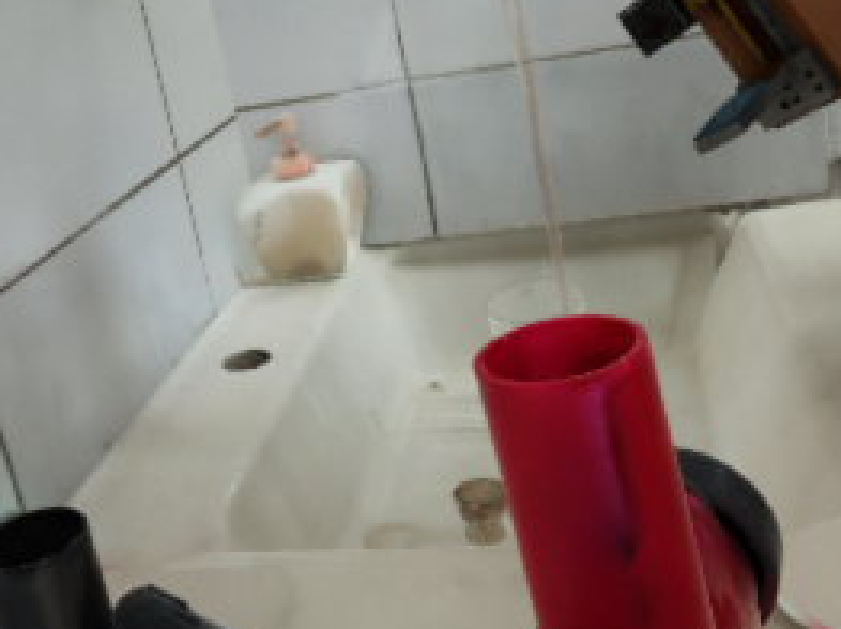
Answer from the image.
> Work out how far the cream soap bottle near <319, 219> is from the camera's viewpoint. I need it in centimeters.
87 cm
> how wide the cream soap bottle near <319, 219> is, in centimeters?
10 cm
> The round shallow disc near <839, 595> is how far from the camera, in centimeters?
42 cm
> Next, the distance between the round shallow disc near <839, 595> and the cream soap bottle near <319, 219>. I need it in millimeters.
510 mm
